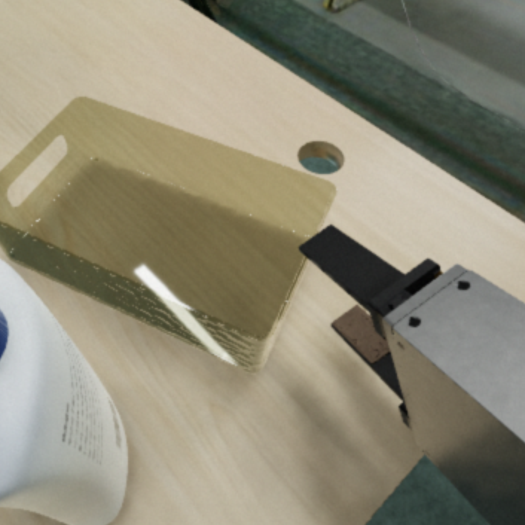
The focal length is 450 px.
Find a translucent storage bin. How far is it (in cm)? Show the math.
Location: (238, 275)
Edge pixels: (16, 156), (301, 282)
Size in pixels = √((301 - 16)² + (282 - 156)²) = 312 px
Real size ≈ 27.3 cm
Depth = focal length × real size / size in pixels = 450 × 27.3 / 312 = 39.4 cm
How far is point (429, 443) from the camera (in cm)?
26.3
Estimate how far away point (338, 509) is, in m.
0.312
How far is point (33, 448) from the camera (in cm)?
16.0
